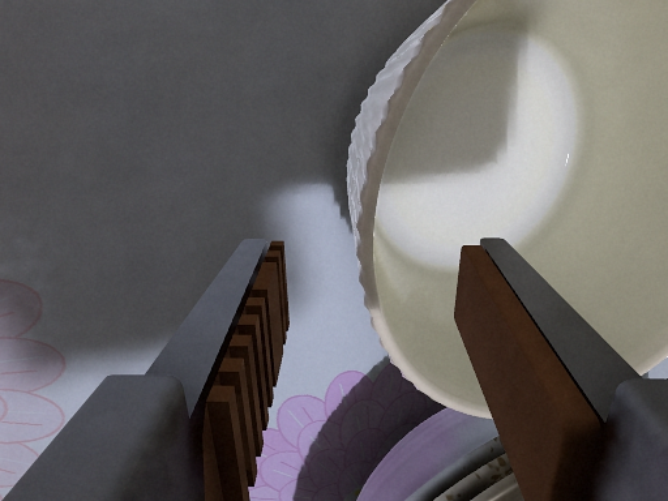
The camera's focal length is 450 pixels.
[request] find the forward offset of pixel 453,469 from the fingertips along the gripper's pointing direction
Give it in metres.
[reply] Approx. 0.025 metres.
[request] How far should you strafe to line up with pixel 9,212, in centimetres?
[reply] 9.2 centimetres left.
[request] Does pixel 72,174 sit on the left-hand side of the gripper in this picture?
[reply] Yes.
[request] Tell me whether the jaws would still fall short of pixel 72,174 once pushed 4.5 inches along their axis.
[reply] No.
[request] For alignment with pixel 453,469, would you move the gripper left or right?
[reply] Right.
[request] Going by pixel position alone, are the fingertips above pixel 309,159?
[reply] No.
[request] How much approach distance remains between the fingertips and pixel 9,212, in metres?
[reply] Approx. 0.041 metres.
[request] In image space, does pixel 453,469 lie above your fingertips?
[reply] No.
